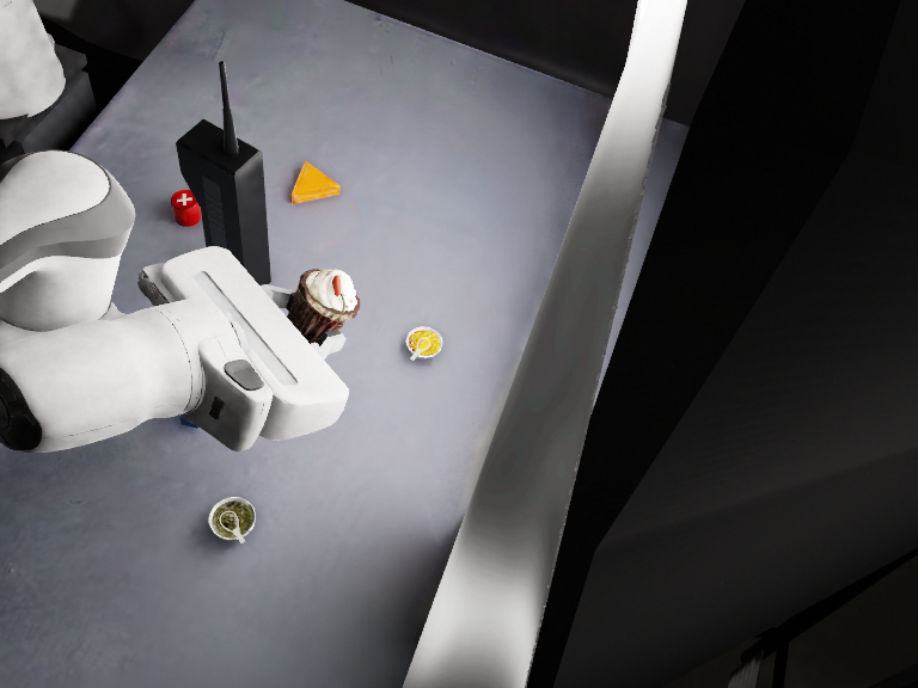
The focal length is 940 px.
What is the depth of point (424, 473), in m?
0.95
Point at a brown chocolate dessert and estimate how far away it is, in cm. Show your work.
Location: (329, 303)
Edge pixels: (300, 276), (342, 327)
Size in pixels = √((342 − 300)² + (327 − 276)²) = 66 px
Actual size ≈ 5.8 cm
Distance from the camera = focal length × actual size / size in pixels = 940 × 5.8 / 66 = 82.6 cm
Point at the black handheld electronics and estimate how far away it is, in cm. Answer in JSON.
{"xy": [225, 210], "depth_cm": 91.9}
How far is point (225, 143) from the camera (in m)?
0.86
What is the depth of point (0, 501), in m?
0.88
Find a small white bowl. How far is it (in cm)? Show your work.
Location: (243, 520)
Edge pixels: (222, 538), (242, 498)
Size in pixels = √((242 − 222)² + (538 − 498)²) = 45 px
Actual size ≈ 4.2 cm
Distance from the camera = focal length × actual size / size in pixels = 940 × 4.2 / 45 = 87.7 cm
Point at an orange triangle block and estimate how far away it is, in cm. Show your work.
Location: (306, 185)
Edge pixels: (296, 181), (331, 195)
Size in pixels = √((331 − 296)² + (195 − 181)²) = 38 px
Actual size ≈ 4.4 cm
Distance from the camera = focal length × actual size / size in pixels = 940 × 4.4 / 38 = 108.8 cm
